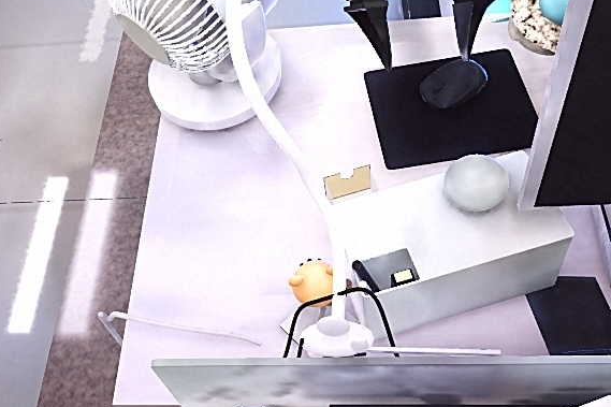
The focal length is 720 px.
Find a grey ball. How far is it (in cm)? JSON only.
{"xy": [467, 173], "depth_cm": 75.4}
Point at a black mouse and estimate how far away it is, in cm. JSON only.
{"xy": [449, 92], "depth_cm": 99.3}
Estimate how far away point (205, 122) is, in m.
1.021
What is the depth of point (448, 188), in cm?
76.4
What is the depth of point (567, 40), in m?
0.517
